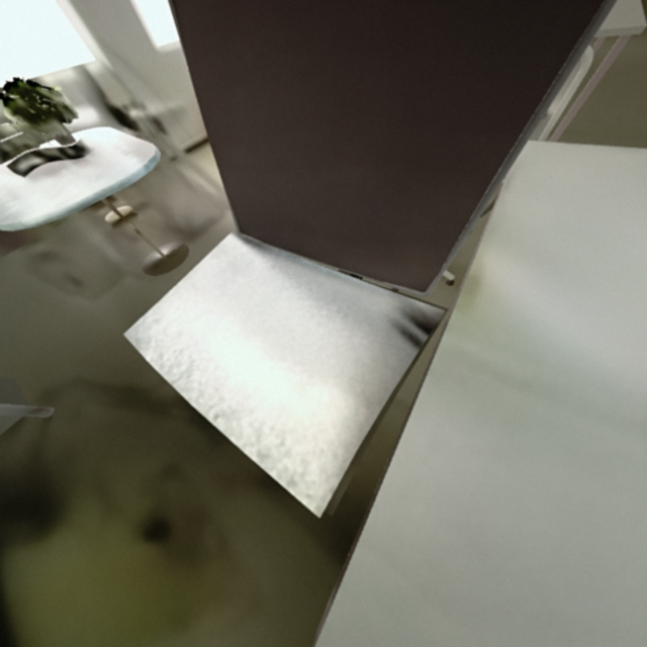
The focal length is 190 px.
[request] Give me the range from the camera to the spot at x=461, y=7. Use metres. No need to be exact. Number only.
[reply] 0.10
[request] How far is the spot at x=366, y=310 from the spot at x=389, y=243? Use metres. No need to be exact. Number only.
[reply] 0.08
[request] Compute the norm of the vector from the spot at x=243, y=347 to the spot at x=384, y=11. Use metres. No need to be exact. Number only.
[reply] 0.29
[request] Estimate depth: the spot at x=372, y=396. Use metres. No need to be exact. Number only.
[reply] 0.20
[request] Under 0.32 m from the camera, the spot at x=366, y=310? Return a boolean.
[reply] True
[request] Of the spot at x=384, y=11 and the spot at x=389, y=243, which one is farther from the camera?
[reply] spot at x=389, y=243
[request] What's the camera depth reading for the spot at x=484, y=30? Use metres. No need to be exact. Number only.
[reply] 0.10
